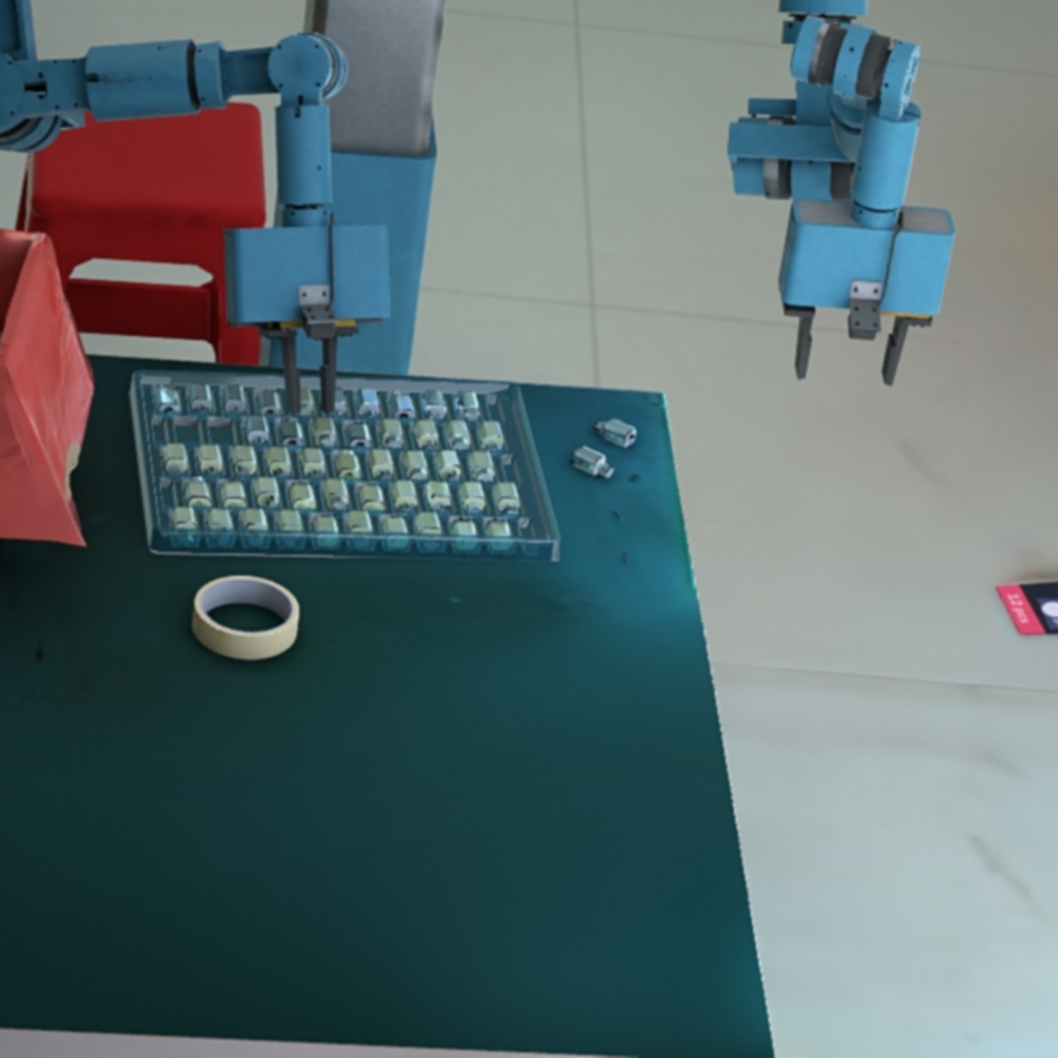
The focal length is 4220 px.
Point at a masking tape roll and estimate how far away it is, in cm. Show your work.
Pixel: (258, 641)
Edges: (192, 611), (297, 623)
Span in the image = sqrt((297 - 192)^2 + (623 - 611)^2) = 106 px
Real span: about 8.8 cm
Depth = focal length * real span / span in the image = 4220 * 8.8 / 106 = 350.3 cm
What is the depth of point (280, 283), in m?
3.741
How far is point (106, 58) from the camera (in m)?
3.791
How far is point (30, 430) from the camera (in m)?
3.463
